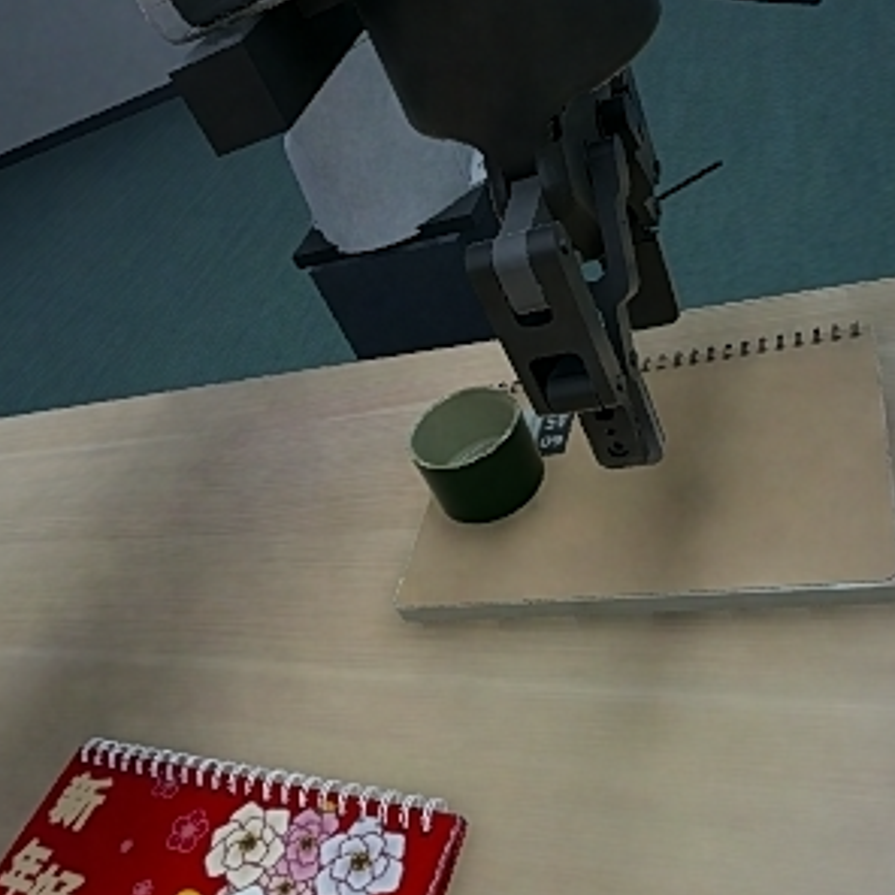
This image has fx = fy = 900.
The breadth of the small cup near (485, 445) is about 5.3 centimetres.
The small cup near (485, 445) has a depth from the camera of 46.0 centimetres.
